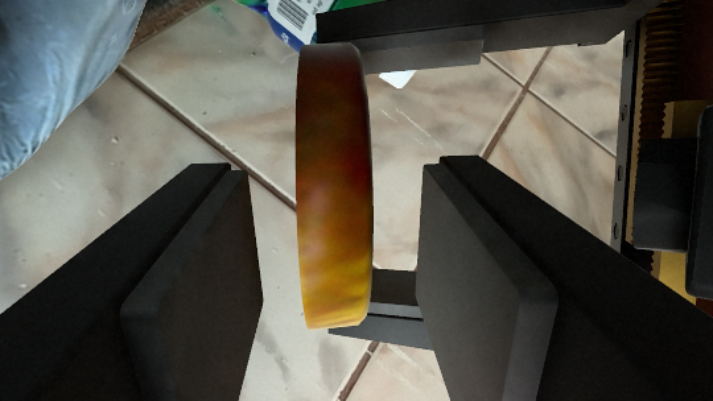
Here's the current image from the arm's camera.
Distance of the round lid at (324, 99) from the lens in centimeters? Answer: 6
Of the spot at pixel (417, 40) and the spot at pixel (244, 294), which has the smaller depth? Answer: spot at pixel (244, 294)
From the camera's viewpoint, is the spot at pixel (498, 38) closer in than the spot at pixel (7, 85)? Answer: yep
